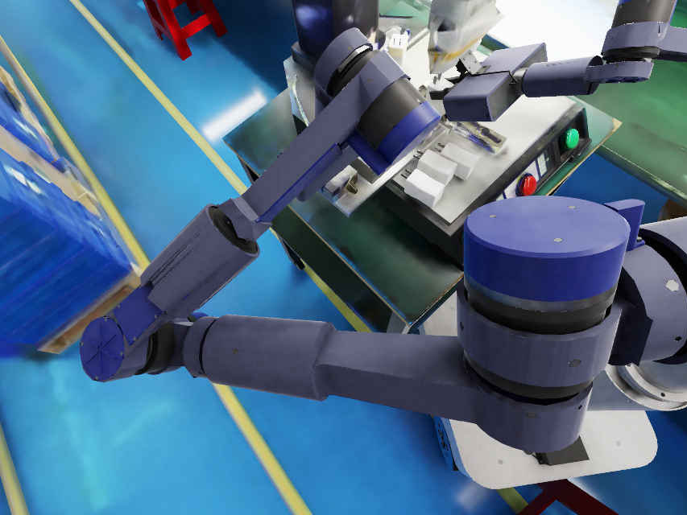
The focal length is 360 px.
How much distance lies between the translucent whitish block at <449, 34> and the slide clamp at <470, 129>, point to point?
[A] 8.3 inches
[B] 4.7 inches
[A]
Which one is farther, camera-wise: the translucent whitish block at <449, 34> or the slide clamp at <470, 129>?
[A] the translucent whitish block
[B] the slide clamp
[B]
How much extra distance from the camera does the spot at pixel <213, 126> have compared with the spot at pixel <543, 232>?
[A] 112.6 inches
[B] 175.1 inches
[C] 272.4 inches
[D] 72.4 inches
[D]
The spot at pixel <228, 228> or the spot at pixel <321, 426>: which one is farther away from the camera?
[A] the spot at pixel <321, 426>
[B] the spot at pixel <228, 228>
[A]
